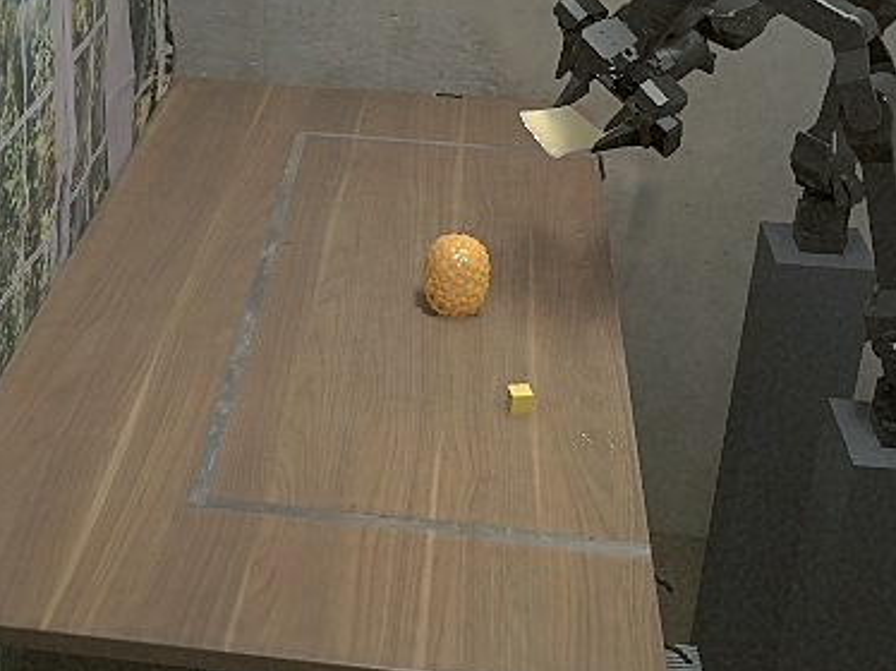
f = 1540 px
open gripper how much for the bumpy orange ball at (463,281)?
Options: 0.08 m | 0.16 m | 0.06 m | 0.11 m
0.08 m
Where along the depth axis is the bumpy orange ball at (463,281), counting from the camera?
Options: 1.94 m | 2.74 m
1.94 m
